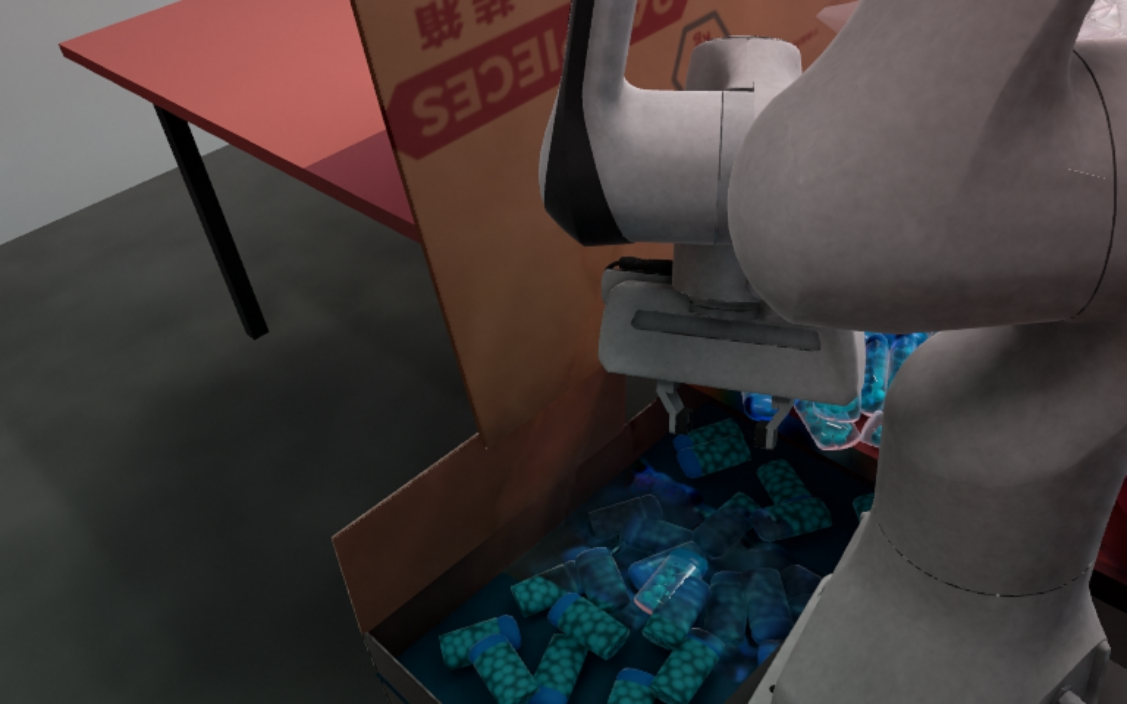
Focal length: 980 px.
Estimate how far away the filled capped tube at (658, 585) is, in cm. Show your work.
Physical size ~ 5.9 cm
Opposite edges: (636, 604), (689, 562)
Size in the image = sqrt((689 - 636)**2 + (604 - 562)**2) = 68 px
Distance = focal length * physical size / size in the image = 980 * 5.9 / 68 = 85.0 cm
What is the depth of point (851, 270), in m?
0.36
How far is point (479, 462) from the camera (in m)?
0.84
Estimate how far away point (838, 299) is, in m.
0.37
